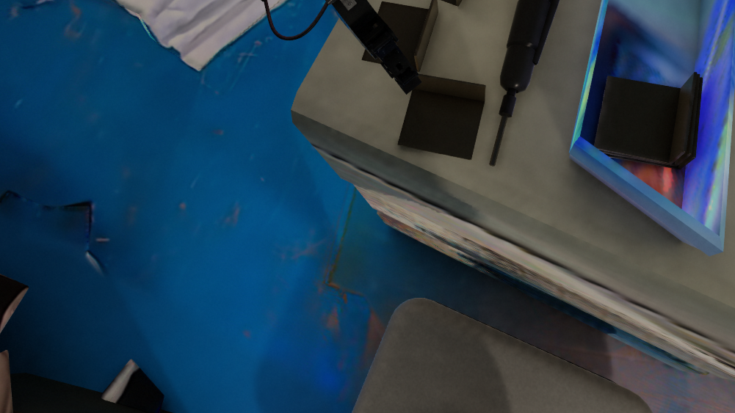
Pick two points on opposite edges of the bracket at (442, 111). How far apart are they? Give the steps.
Actual span ≈ 8.0 cm
Edges: (434, 153), (450, 79)
Span in the image = √((450 - 434)² + (153 - 79)²) = 76 px
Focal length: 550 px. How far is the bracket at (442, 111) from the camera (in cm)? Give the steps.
Depth = focal length × actual span / span in the image = 550 × 8.0 / 76 = 57.9 cm
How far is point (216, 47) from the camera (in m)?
1.640
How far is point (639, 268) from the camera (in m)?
0.518
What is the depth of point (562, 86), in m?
0.577
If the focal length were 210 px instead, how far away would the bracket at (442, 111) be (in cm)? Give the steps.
Depth = focal length × actual span / span in the image = 210 × 8.0 / 76 = 22.1 cm
